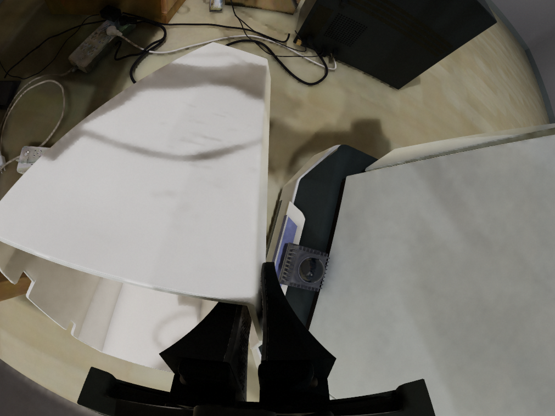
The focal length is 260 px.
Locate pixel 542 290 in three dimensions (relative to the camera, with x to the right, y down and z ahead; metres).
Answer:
(0.210, 0.065, 0.117)

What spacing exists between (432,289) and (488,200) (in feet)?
0.354

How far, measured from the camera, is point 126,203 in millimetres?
105

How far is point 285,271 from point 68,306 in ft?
1.035

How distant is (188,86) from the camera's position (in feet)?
0.701

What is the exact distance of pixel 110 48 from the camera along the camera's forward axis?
522 millimetres

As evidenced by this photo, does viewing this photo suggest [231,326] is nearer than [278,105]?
Yes

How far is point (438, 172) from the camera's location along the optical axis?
0.263 m

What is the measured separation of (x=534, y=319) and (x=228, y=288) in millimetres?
229

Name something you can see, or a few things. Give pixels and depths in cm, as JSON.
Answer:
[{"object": "white power strip", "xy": [90, 47], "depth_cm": 48.4}]

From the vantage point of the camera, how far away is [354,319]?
0.316 m

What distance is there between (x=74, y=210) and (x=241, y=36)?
767 millimetres

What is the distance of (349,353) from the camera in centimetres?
29.6

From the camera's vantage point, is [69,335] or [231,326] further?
[69,335]

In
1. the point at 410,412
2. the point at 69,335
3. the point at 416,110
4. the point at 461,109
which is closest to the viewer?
the point at 410,412

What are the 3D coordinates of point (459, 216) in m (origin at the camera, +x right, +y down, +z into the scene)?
(0.190, 0.009, 0.221)

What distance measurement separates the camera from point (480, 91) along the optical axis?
3.494ft

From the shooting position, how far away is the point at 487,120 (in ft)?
3.404
